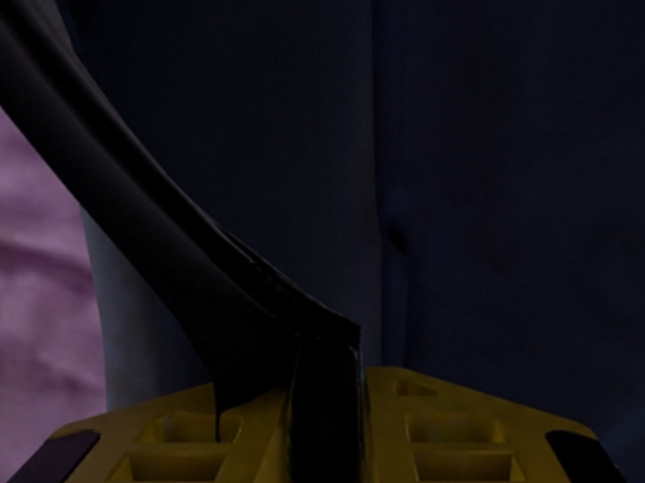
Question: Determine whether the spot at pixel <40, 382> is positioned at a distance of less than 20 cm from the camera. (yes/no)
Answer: No.

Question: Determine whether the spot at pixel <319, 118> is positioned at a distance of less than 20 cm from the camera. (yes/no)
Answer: No.

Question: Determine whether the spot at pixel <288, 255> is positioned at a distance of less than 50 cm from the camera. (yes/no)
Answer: Yes.

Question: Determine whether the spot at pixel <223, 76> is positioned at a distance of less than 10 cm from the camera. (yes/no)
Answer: No.

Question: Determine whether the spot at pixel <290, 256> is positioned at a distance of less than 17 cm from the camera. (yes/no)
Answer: No.

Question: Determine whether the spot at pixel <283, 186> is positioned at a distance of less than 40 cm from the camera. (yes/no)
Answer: Yes.

